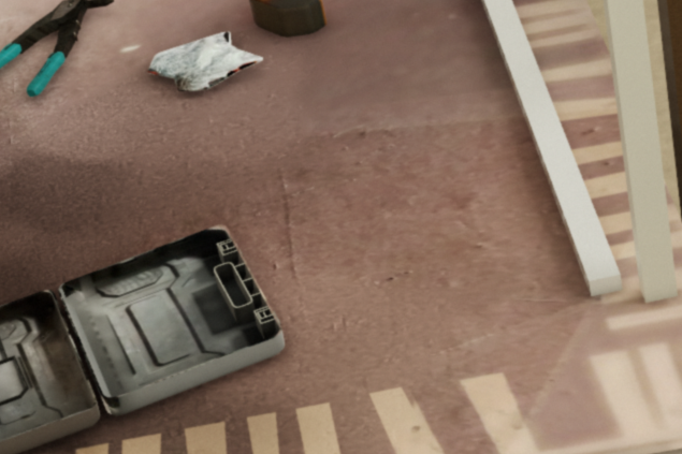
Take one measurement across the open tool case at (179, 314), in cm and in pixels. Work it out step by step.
Actual size ≈ 24.2 cm
Opposite edges: (82, 353), (258, 284)
Size in the image = √((258 − 82)² + (353 − 284)²) = 189 px
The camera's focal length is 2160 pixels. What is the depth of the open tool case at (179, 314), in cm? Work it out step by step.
Distance = focal length × actual size / size in the image = 2160 × 24.2 / 189 = 276.6 cm
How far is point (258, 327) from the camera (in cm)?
272.6
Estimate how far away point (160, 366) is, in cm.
270.5
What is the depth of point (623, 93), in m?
2.469
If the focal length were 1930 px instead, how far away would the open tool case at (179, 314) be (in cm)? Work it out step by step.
Distance = focal length × actual size / size in the image = 1930 × 24.2 / 189 = 247.1 cm
